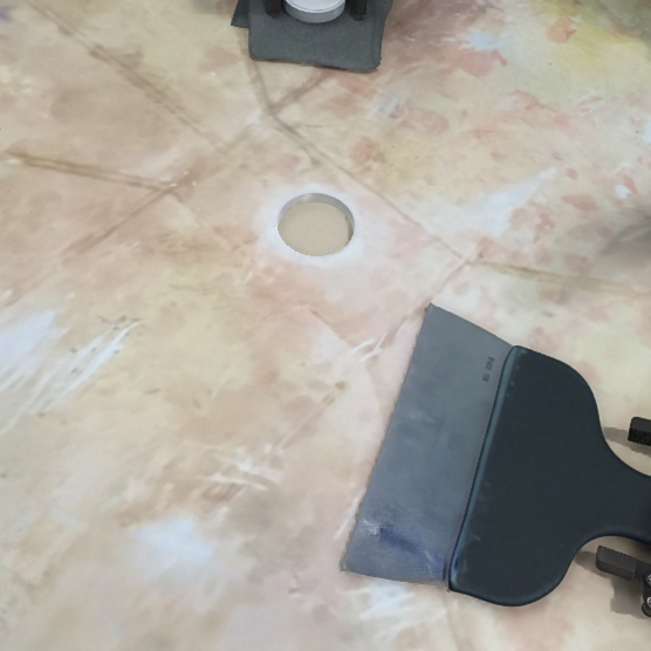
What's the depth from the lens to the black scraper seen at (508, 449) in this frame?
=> ~38.1 cm.
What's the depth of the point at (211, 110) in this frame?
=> ~49.7 cm.
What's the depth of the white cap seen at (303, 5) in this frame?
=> ~53.4 cm.
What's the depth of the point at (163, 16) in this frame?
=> ~54.1 cm.
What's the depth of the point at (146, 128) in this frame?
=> ~48.6 cm.
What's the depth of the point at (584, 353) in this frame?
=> ~42.1 cm.
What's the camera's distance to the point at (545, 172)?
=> ~48.7 cm.
